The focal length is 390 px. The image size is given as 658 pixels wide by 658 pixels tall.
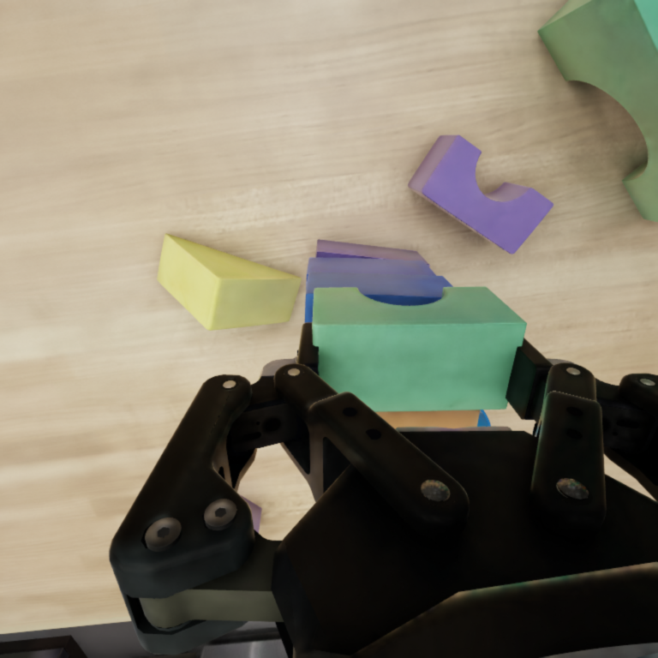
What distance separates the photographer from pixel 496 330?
5.36 inches

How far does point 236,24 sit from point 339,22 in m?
0.061

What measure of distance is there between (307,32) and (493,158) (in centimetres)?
14.2

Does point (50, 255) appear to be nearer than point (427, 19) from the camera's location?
No

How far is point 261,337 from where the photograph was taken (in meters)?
0.317

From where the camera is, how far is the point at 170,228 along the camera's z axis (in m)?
0.279

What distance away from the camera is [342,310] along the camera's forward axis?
5.74 inches

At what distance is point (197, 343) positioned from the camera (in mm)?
318

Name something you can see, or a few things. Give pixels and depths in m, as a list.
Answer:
- purple arch (448,161): 0.229 m
- purple block (365,250): 0.268 m
- smaller green arch (433,367): 0.142 m
- yellow triangle (236,299): 0.258 m

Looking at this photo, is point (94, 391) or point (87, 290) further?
point (94, 391)

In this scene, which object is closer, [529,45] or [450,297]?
[450,297]

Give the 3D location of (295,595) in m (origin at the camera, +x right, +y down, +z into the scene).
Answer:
(-0.005, 0.043, 0.063)

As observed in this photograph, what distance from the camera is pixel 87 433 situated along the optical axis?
1.159ft

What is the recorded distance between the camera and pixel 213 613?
0.071 m

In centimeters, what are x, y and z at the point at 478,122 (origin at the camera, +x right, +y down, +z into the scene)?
(9.8, -13.5, 25.6)

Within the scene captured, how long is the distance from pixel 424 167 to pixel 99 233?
9.05 inches

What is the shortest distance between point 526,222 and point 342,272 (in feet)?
0.410

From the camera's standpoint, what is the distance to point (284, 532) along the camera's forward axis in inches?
16.22
